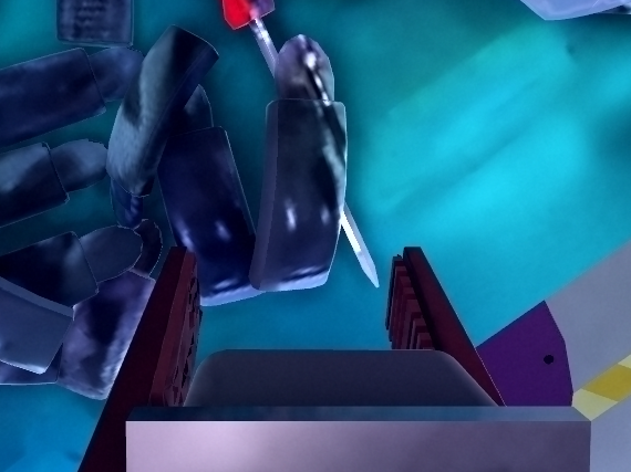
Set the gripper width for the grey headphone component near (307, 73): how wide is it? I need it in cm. approx. 2.9 cm
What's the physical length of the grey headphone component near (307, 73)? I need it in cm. approx. 8.7 cm
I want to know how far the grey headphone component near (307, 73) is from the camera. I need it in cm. approx. 18.8 cm
